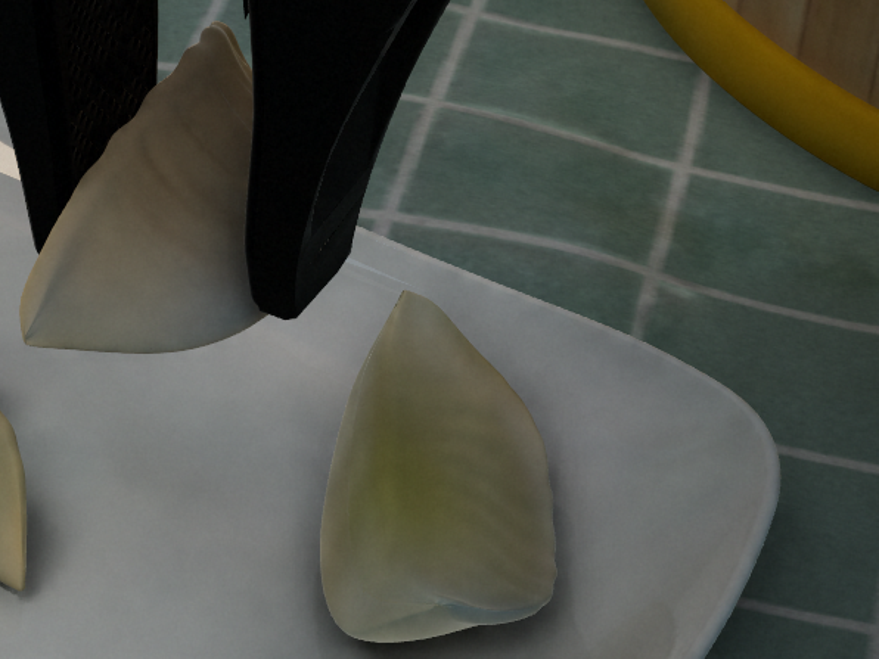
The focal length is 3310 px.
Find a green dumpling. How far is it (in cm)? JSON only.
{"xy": [398, 482], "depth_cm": 47.3}
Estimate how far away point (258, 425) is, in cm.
52.0
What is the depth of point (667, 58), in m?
0.632
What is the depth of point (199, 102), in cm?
43.1
